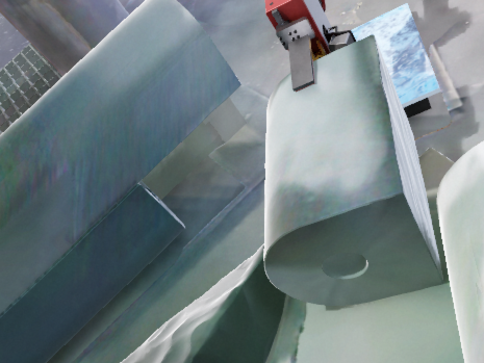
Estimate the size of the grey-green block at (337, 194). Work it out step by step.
Physical size ≈ 24.2 cm
Edge pixels: (314, 80), (360, 303)
Size in the image = √((360 − 314)² + (303 − 80)²) = 228 px
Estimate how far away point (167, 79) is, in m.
0.77
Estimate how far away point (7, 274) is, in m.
0.78
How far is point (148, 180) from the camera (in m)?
1.02
